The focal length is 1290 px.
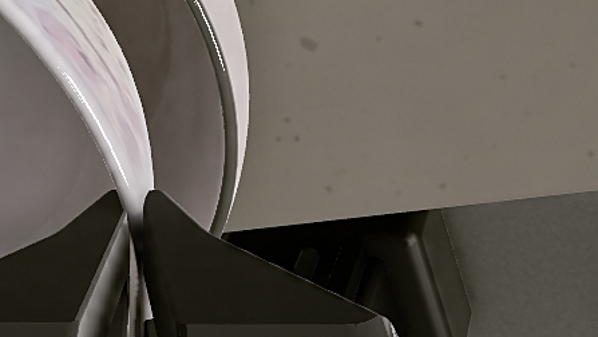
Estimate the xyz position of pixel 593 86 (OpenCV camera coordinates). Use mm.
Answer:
(56, -16, 254)

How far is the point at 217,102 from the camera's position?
9.79 inches

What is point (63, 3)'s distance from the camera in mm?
176

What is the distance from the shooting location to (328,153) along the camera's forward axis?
274mm

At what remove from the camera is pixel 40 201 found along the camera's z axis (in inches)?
9.11

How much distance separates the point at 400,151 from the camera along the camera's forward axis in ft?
0.887

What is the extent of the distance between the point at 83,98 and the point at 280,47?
0.358ft

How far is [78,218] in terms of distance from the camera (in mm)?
159

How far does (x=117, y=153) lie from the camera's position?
16.3 cm

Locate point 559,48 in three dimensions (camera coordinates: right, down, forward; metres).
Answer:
(0.049, -0.023, 0.252)

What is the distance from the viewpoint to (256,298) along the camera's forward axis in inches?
4.78

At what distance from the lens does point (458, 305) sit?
3.261 ft

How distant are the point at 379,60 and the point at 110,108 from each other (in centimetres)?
10.1

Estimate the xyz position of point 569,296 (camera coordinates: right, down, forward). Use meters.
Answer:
(0.202, 0.095, 1.012)

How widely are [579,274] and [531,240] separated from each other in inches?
1.73

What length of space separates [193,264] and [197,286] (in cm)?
1.0
